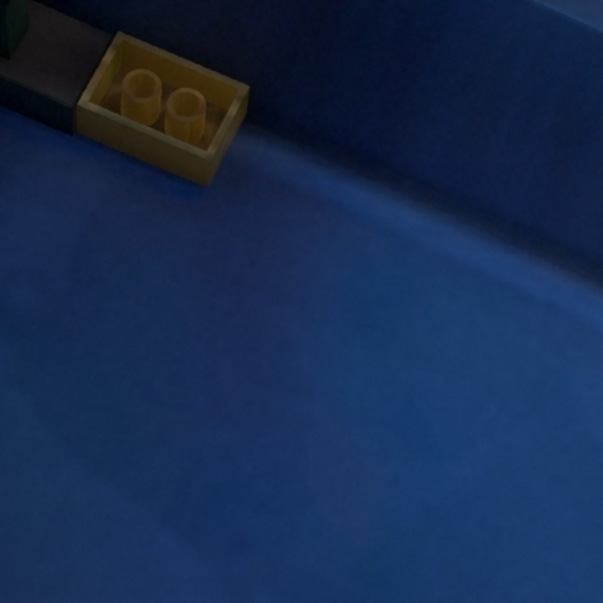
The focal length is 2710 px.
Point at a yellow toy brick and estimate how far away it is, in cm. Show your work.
Pixel: (164, 120)
Edge pixels: (91, 79), (233, 139)
Apparent span = sqrt((233 - 91)^2 + (139 - 79)^2) = 154 px
Actual span ≈ 2.5 cm
Depth = focal length * actual span / apparent span = 2710 * 2.5 / 154 = 44.0 cm
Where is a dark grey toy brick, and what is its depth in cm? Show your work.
Pixel: (49, 55)
Edge pixels: (15, 111), (57, 11)
Apparent span = sqrt((57 - 15)^2 + (111 - 11)^2) = 108 px
Actual span ≈ 1.8 cm
Depth = focal length * actual span / apparent span = 2710 * 1.8 / 108 = 45.2 cm
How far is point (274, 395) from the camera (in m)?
0.44
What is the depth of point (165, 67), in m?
0.45
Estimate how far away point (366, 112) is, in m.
0.45
